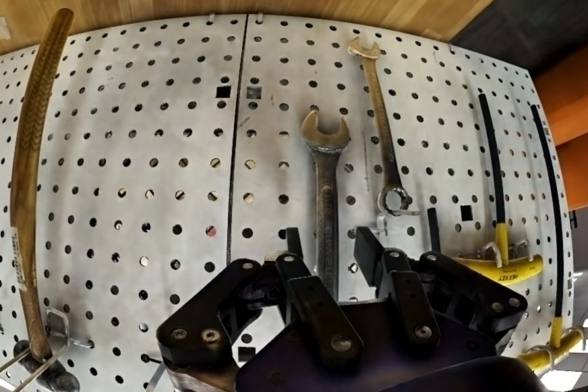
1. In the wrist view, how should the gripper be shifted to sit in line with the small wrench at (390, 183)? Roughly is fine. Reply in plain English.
Translate 2 inches right and 1 inch up.
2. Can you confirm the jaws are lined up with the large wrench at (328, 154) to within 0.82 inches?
nope
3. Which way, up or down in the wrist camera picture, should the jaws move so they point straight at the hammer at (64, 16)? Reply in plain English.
Looks like up.
